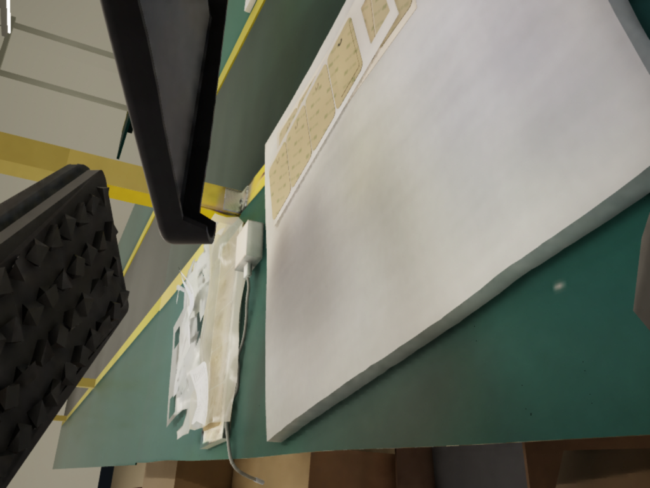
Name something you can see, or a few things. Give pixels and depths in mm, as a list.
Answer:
- white cable (246, 323): 739 mm
- white power adapter (252, 244): 745 mm
- black phone case (156, 33): 141 mm

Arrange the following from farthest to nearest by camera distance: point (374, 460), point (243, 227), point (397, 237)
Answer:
point (374, 460)
point (243, 227)
point (397, 237)

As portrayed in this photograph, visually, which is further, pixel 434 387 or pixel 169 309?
pixel 169 309

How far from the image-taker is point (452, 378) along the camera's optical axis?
1.146 feet

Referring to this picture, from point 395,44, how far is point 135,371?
4.465 ft

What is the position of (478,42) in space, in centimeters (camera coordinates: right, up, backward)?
(9.4, 12.3, -36.0)

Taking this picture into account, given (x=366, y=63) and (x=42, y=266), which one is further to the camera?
(x=366, y=63)

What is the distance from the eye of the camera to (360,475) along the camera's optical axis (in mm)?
1094

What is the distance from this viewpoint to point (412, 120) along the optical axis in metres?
0.41

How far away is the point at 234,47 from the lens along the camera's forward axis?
1225 mm

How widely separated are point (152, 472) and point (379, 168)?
56.68 inches

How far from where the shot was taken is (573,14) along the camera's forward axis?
0.29 metres

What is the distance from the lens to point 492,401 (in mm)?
314

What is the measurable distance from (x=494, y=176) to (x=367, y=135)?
0.17 m

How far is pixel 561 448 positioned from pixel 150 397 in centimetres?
84.7

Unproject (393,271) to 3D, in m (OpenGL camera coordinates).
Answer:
(0.047, -0.019, -0.403)

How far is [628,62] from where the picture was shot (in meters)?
0.26

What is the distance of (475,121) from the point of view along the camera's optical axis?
348mm
